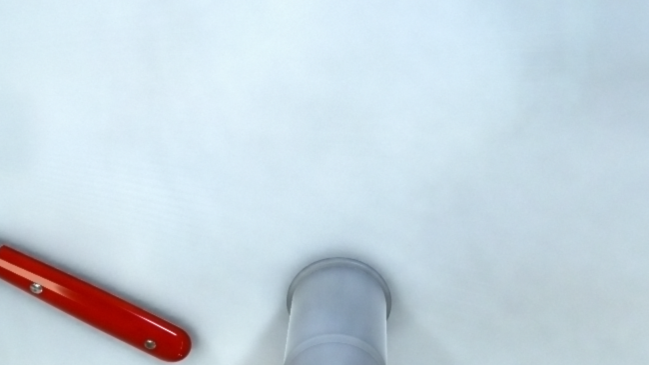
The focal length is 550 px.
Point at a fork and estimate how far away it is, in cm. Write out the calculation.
Position in the image: (165, 343)
Edges: (79, 319), (96, 286)
Size in the image = sqrt((96 - 79)^2 + (319 - 286)^2) = 37 px
Actual size: about 1.7 cm
Depth = focal length * actual size / size in the image = 550 * 1.7 / 37 = 25.3 cm
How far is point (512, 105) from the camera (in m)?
0.21
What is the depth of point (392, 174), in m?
0.22
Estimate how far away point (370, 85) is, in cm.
20.3
